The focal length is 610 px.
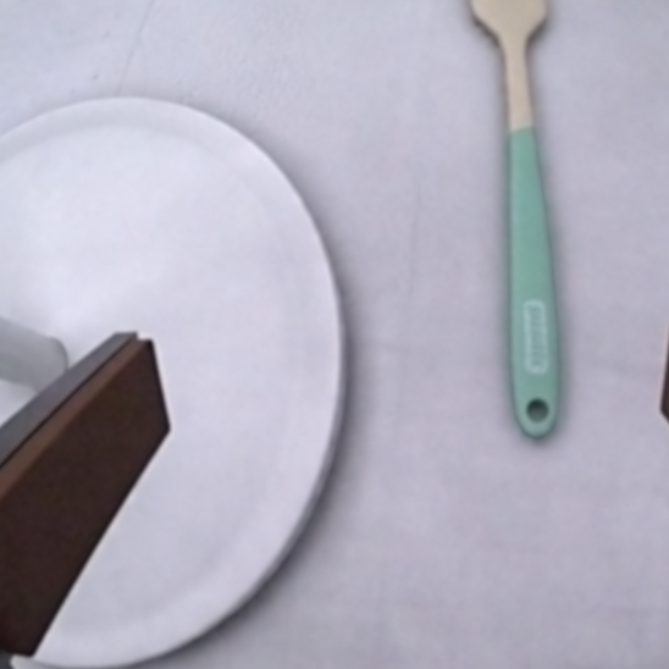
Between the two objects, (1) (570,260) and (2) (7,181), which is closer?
(1) (570,260)

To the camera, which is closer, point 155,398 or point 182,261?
point 155,398

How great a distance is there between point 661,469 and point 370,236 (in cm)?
12.2

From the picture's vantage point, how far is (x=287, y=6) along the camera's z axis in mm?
231

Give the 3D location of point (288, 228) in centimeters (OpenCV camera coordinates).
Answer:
(-1.5, -3.4, 19.4)

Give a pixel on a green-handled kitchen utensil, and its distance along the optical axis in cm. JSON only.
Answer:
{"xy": [531, 308], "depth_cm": 18.1}

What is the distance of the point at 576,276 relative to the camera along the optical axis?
189mm

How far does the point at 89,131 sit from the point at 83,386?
18.3cm

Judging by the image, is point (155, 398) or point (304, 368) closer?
point (155, 398)

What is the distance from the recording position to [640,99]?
20.1cm

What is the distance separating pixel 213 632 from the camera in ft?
0.59

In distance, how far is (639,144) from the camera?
0.20 metres

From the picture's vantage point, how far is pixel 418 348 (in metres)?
0.19

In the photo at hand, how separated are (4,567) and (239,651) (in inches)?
5.99

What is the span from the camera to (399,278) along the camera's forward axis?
0.20 metres

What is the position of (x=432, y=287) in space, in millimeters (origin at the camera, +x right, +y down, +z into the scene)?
(31, -15, 194)

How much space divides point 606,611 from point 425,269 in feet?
0.41

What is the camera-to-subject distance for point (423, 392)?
18.7cm
